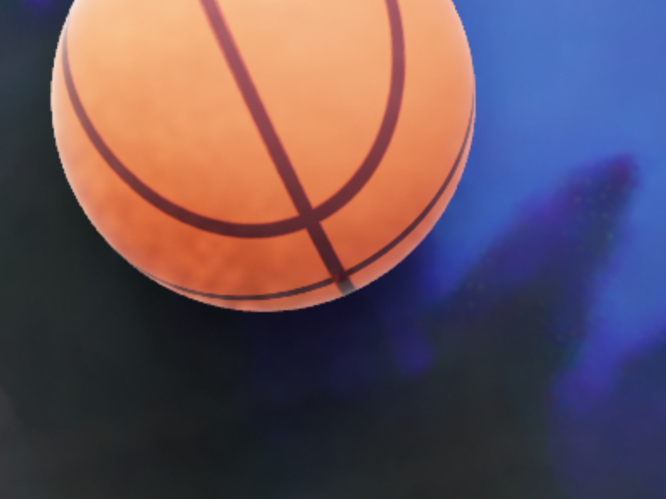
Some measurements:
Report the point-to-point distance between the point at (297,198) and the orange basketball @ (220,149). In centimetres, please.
1.2 cm
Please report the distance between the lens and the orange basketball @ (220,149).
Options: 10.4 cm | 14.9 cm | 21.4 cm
14.9 cm
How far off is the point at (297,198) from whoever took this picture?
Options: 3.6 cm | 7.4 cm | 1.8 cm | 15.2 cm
15.2 cm
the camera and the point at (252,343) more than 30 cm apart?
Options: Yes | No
No
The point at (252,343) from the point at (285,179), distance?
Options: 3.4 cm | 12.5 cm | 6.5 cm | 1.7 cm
6.5 cm
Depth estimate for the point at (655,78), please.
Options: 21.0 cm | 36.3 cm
21.0 cm
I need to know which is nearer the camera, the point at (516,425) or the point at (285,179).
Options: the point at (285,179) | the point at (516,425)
the point at (285,179)
